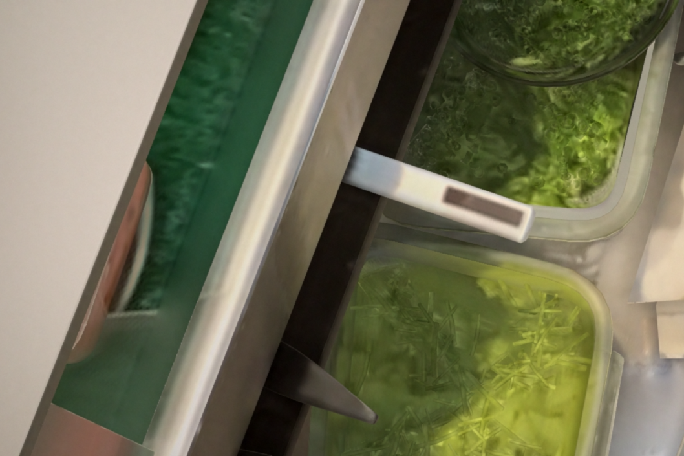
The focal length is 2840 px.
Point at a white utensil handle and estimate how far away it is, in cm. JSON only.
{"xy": [432, 186], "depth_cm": 156.2}
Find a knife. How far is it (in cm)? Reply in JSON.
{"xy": [317, 392], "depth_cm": 154.9}
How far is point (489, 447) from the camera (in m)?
1.742
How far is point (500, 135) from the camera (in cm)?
172.8
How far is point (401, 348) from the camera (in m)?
1.767
